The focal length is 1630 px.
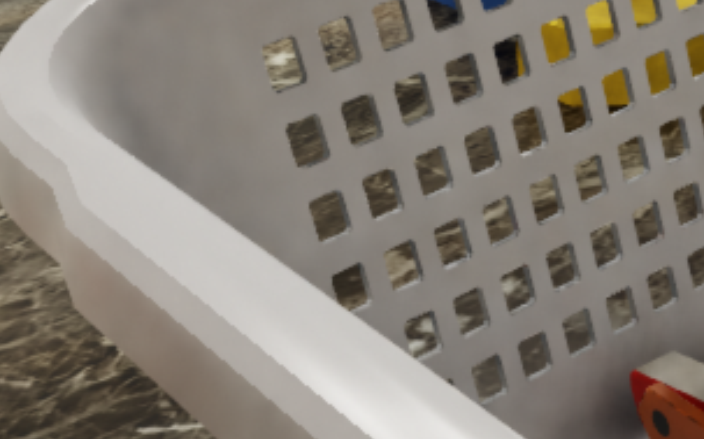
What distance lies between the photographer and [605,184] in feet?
0.97

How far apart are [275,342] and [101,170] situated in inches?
1.76

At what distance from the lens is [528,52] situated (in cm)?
28.2

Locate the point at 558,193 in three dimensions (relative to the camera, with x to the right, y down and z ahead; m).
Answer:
(0.037, -0.005, 0.290)

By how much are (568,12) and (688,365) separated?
0.07 m

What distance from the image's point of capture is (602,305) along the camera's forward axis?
297 millimetres

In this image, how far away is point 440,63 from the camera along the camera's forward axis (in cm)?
27.4

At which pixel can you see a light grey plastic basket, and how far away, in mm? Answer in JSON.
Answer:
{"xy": [189, 182], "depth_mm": 248}

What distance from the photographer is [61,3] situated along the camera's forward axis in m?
0.24

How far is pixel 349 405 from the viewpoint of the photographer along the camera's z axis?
145mm

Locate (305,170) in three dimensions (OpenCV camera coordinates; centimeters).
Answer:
(-0.7, -0.8, 26.4)

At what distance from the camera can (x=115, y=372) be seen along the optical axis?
0.35m

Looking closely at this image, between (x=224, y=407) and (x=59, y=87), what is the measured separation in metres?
0.07

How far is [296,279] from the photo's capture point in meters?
0.17
